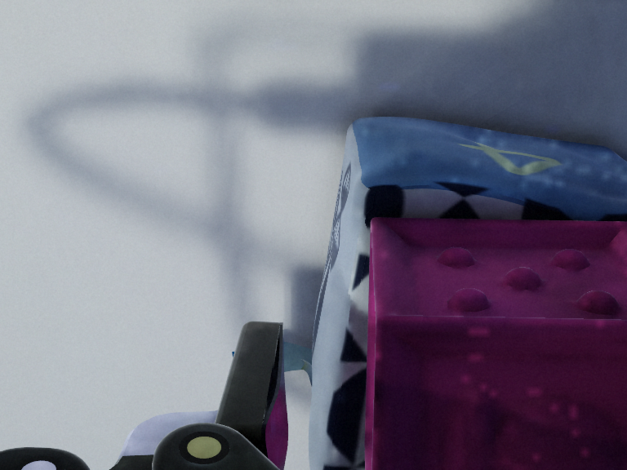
**Question:** How far from the spot at pixel <537, 232> is the spot at pixel <15, 359>? I need it in cm. Number only.
**Answer:** 17.9

**Question:** Would you say the spot at pixel <516, 380> is behind the spot at pixel <538, 189>, depth-wise, from the camera's view? (Y/N)
**Answer:** N

**Question:** What's the distance to the spot at pixel <15, 359> from the camera position? I need it in cm. Number only.
**Answer:** 29.8

**Question:** Which is the more distant of the spot at pixel <409, 80> and the spot at pixel <574, 191>?
**Answer:** spot at pixel <409, 80>

**Question:** In this photo, does the spot at pixel <537, 232> lie less than 10 cm from the point the shot was taken from? (Y/N)
**Answer:** N

**Question:** What distance is there between the spot at pixel <574, 191> and the spot at pixel <409, 80>? I need it in cm. Number only.
**Answer:** 7.7

**Question:** Looking at this photo, what's the depth of the spot at pixel <26, 336>? I need it in cm. Number only.
**Answer:** 29.6

